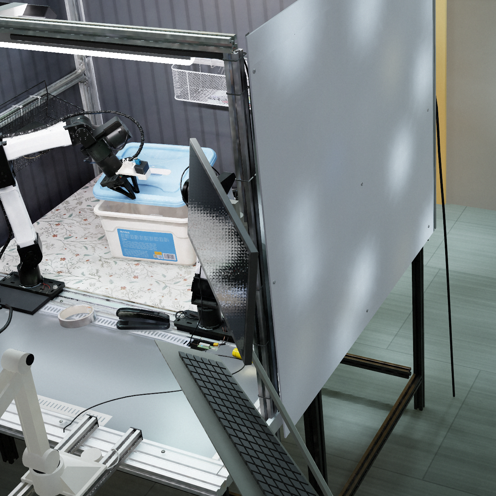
how wide would u say the black stapler is
1) 6 centimetres
2) 12 centimetres
3) 27 centimetres
-> 1) 6 centimetres
Estimate the real-world distance between the white mesh basket at <209, 101> and the computer keyboard at <266, 451>.
1) 166 centimetres
2) 284 centimetres
-> 1) 166 centimetres
What's the z-distance of the black stapler from the camera?
1) 279 centimetres
2) 495 centimetres
-> 1) 279 centimetres
